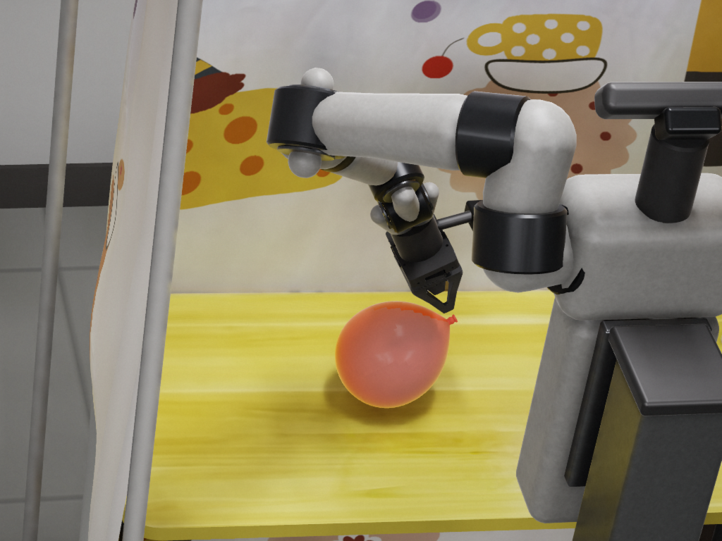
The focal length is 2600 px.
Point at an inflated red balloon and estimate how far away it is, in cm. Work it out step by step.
Position in the image: (383, 375)
Opposite edges: (375, 406), (405, 301)
Size in pixels = √((405 − 375)² + (406 − 301)²) = 109 px
Physical size ≈ 13.8 cm
Depth = focal length × physical size ÷ size in pixels = 2600 × 13.8 ÷ 109 = 329.2 cm
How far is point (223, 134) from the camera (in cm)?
326.3
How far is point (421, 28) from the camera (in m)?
3.20
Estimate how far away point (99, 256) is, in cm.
469.4
